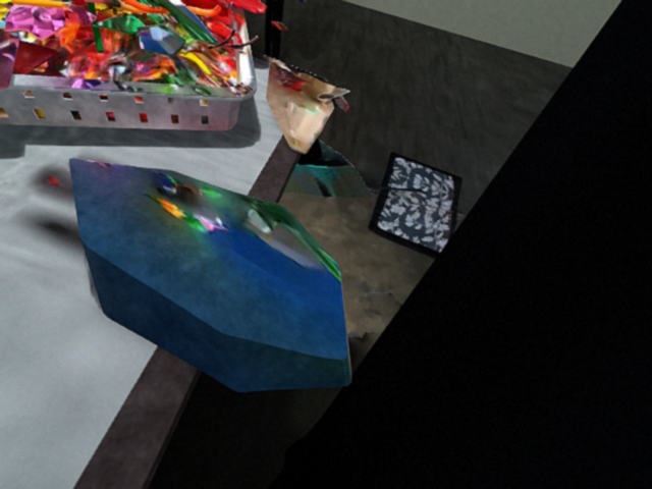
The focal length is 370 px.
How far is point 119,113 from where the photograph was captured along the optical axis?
1.451ft

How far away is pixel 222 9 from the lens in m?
0.522

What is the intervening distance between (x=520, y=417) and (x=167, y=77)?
0.484 metres

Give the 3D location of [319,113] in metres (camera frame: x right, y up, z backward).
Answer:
(-0.010, 0.200, -0.559)

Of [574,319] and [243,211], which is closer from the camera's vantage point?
[574,319]

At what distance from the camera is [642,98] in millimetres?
123

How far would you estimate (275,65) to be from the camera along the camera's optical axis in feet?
1.998

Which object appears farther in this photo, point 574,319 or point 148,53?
point 148,53

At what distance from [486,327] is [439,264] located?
0.342 feet

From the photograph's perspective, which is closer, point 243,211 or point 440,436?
point 440,436

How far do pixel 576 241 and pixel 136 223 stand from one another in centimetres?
33.9

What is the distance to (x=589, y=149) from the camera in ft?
0.455

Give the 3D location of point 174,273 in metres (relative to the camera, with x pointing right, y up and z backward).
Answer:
(-0.132, -0.025, -0.319)

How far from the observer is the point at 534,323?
0.163 meters

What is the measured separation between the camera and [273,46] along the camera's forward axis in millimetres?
1469

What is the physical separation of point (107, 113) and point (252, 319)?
0.326m

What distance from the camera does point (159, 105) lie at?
17.41 inches
